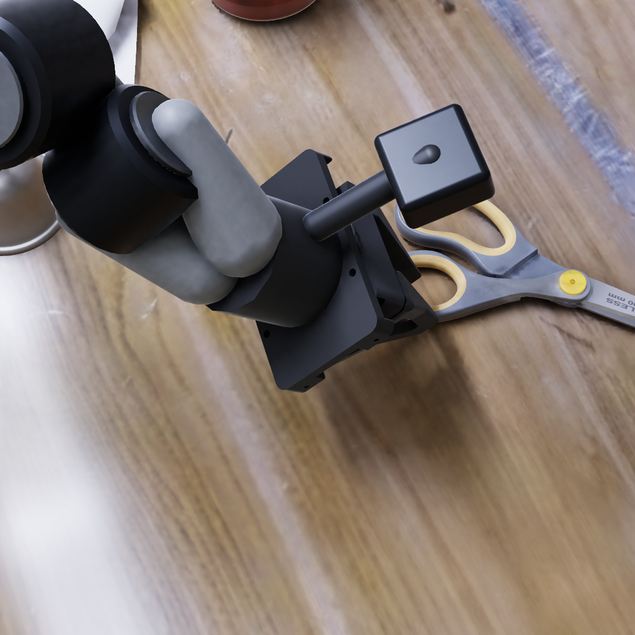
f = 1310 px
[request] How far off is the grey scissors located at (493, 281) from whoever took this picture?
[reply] 716 millimetres
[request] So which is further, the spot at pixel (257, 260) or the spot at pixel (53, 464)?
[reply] the spot at pixel (53, 464)
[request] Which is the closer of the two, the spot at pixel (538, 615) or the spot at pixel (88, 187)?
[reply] the spot at pixel (88, 187)
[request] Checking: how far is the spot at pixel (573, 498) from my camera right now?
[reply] 672 millimetres
